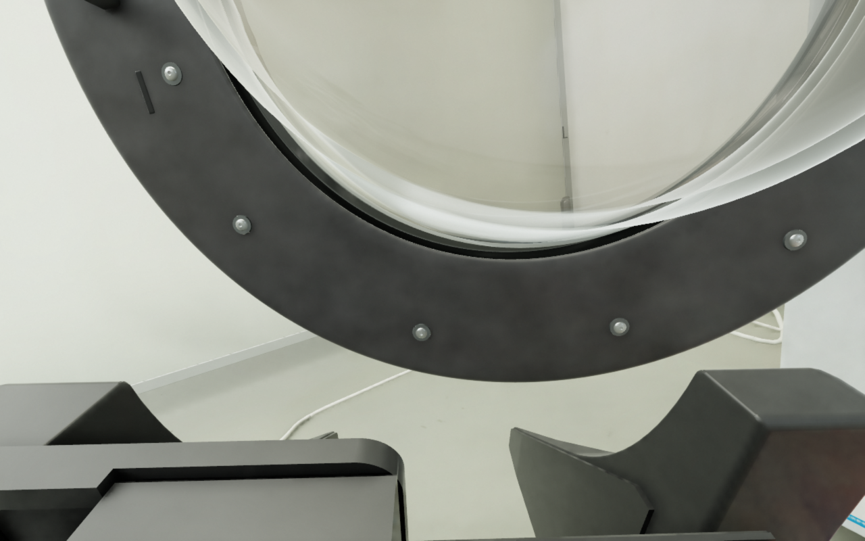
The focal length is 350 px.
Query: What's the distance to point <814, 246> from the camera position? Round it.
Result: Roughly 0.17 m
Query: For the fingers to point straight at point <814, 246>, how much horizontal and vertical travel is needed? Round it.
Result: Right: 0.19 m, then up: 0.07 m
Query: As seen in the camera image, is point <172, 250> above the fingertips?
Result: Yes
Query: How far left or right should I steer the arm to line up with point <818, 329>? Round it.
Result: Right: 0.31 m
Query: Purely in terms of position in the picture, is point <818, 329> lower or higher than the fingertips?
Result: Higher
